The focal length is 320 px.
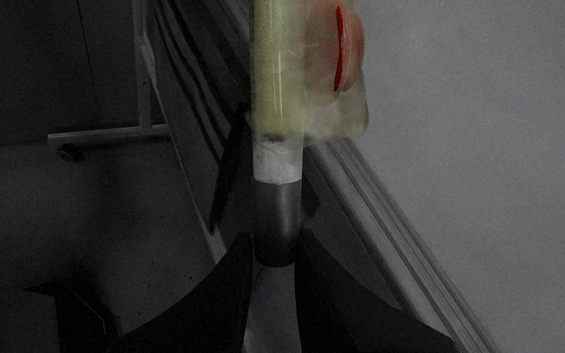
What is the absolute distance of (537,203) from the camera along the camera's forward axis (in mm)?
120

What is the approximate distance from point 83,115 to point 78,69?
0.176 metres

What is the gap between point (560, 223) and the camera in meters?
0.116

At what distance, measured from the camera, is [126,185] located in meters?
1.048

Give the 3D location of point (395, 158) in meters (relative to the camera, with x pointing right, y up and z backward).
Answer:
(0.051, 0.008, -0.148)

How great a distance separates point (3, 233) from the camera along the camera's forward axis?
854 mm

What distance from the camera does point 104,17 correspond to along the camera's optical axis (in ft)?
2.875

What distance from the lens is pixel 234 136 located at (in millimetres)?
367

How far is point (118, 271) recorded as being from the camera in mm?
878

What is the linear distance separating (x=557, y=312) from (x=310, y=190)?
0.575 ft

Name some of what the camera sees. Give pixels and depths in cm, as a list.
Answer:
- black cylinder [278, 211]: 9.9 cm

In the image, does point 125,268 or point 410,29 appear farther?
point 125,268

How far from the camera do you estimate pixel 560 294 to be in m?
0.110

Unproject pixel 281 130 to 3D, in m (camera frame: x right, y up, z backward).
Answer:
(0.000, 0.013, -0.091)

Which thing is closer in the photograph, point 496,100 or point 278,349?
point 496,100

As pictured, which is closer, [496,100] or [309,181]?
[496,100]

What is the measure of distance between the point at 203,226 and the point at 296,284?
476 millimetres

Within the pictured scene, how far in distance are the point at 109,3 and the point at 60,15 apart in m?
0.123
